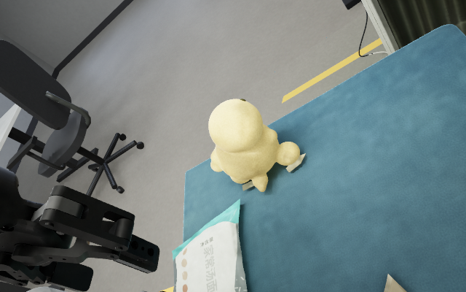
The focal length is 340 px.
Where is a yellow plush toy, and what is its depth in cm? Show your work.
Location: (258, 150)
Edges: (225, 172), (266, 126)
Size in the image = √((266 − 225)² + (172 − 126)²) = 62 px
Physical size ≈ 11.3 cm
Distance = focal length × physical size ÷ size in the image = 340 × 11.3 ÷ 62 = 62.0 cm
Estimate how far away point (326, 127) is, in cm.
62.4
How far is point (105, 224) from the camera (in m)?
0.25
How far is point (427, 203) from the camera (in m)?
0.45
